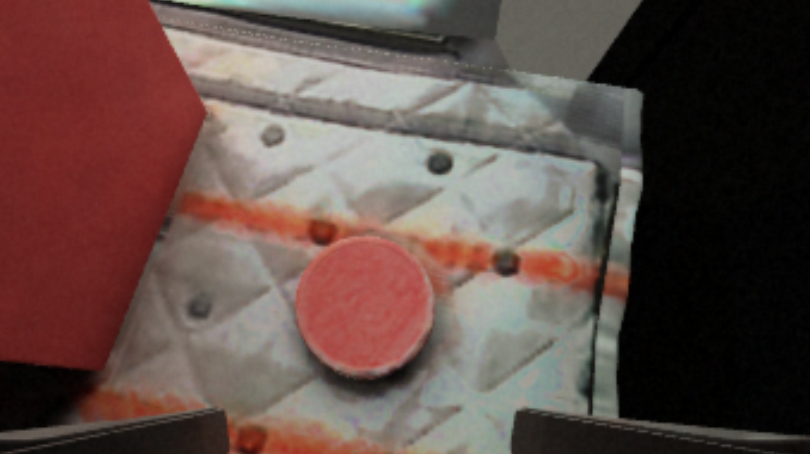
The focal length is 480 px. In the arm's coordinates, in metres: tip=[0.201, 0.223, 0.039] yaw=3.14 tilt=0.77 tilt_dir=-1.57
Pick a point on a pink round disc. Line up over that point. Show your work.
Pink round disc: pixel (357, 333)
Spot straight below the gripper: (367, 419)
Offset right in the picture ≈ -0.003 m
Offset up in the picture ≈ 0.024 m
Picture right, in the arm's axes = (cos(yaw), sin(yaw)) = (cos(3.14), sin(3.14)) = (-1.000, 0.002)
Picture up, in the arm's axes = (-sin(yaw), cos(yaw)) = (-0.002, -1.000)
Move = offset right × picture right + offset up × picture up = -0.003 × (-1.000, 0.002) + 0.024 × (-0.002, -1.000) = (0.003, -0.024) m
Goal = tip + move = (0.201, 0.223) + (0.003, -0.024) = (0.204, 0.199) m
Length of the move = √(0.003² + (-0.024)²) = 0.024 m
Lined up to begin with (within 0.02 m)? 0.024 ≥ 0.02, so no
